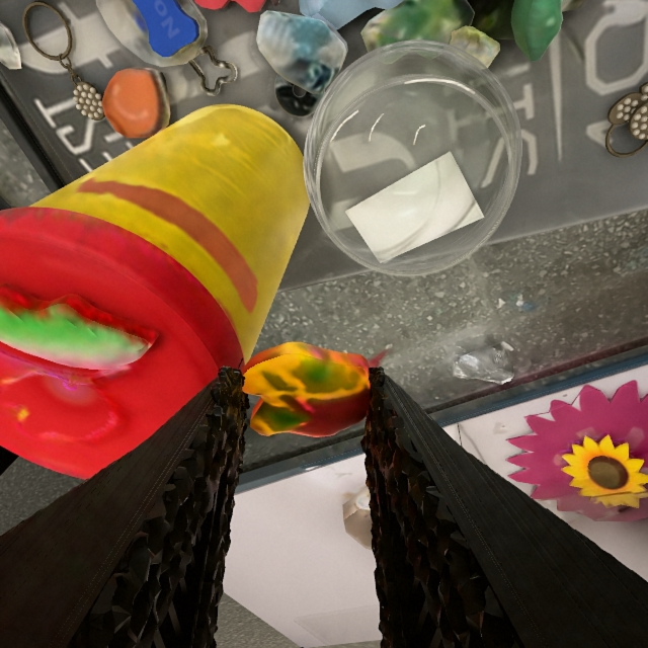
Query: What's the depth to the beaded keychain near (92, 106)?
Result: 0.228 metres
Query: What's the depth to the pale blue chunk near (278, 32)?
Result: 0.179 metres
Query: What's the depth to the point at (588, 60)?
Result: 0.197 metres
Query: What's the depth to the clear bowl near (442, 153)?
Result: 0.221 metres
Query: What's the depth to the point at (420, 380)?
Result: 0.806 metres
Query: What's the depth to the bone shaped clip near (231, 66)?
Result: 0.211 metres
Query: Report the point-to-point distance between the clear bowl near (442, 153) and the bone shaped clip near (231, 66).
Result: 0.109 metres
